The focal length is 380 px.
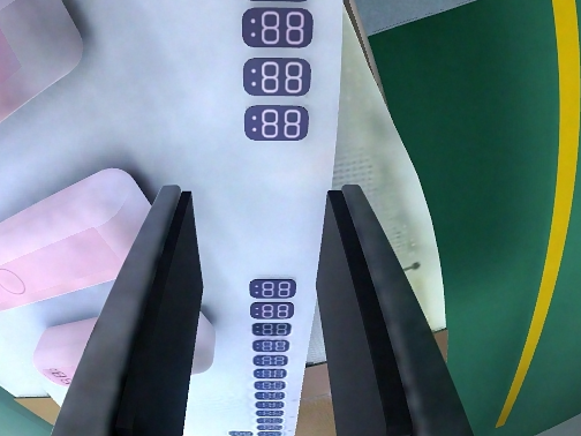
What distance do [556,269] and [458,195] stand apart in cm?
74.8

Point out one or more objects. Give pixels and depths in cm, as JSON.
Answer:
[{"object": "pink case", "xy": [4, 58], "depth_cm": 6.1}, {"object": "display sticker", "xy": [277, 129], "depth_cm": 10.3}]

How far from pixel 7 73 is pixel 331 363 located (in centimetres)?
9.5

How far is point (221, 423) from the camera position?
22.7 cm

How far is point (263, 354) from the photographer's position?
0.173 metres

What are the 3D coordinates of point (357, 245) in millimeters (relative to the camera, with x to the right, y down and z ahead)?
(11, 5, 63)

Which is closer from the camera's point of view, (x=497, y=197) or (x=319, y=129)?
(x=319, y=129)

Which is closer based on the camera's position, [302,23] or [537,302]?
[302,23]

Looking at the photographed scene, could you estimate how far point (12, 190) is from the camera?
109 mm

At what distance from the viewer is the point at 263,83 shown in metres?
0.095

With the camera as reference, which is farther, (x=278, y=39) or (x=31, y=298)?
(x=31, y=298)

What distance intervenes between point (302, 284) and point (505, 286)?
4.957ft

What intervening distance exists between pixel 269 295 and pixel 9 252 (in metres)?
0.096

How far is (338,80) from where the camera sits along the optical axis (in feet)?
0.317

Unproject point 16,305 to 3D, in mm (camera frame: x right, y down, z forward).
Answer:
(-102, 34, 112)

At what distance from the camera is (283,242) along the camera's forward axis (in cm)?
13.0

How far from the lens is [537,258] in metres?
1.267

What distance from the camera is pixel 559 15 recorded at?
28.22 inches
